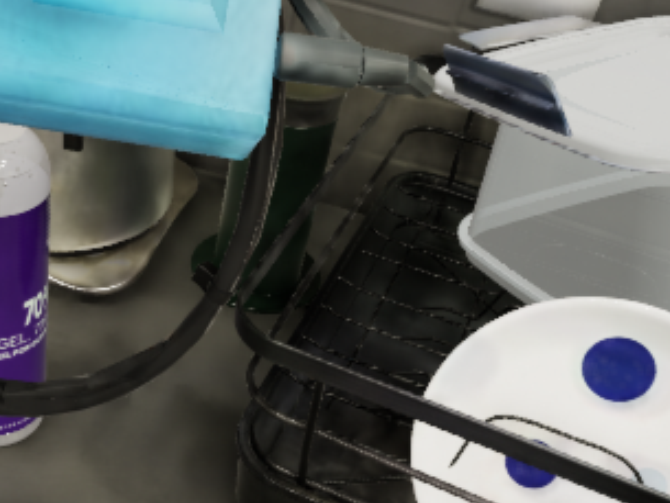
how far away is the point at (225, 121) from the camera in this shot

I'd say 5.4 inches.

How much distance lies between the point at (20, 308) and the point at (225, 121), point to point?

It's about 9.7 inches.

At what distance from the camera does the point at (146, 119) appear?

Depth: 5.4 inches.

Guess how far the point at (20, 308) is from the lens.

About 13.9 inches from the camera.

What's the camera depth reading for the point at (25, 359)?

Roughly 14.6 inches from the viewpoint.

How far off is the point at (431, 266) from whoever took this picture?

Around 22.5 inches.

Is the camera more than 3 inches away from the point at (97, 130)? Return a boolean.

true

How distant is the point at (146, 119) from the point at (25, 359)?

roughly 10.5 inches

